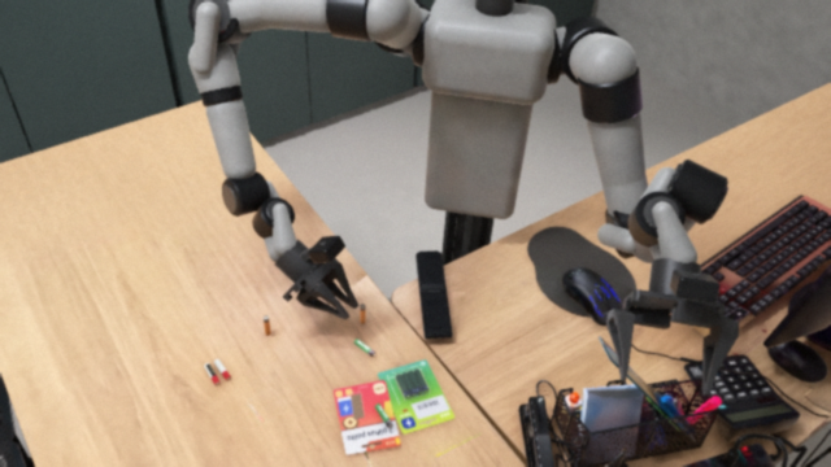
The distance from the black remote located at column 433, row 284 to the black stapler located at column 530, row 411 is 0.3 metres.
